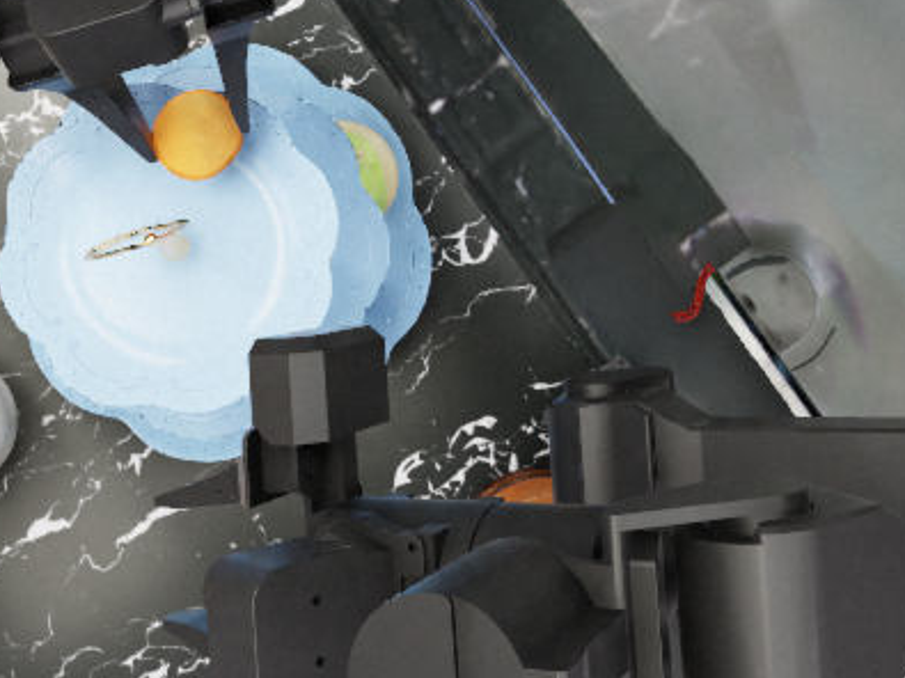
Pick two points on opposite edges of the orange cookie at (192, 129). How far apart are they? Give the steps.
Actual span ≈ 4.1 cm
Opposite edges: (178, 94), (211, 176)
Apparent span = √((211 - 178)² + (176 - 94)²) = 88 px
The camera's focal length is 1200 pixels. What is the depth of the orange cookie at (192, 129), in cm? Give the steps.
Depth = focal length · actual span / apparent span = 1200 · 4.1 / 88 = 55.9 cm
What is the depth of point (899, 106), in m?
0.81
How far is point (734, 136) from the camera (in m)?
0.80
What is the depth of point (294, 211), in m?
0.58
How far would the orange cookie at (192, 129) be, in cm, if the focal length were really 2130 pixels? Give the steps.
Depth = focal length · actual span / apparent span = 2130 · 4.1 / 88 = 99.2 cm
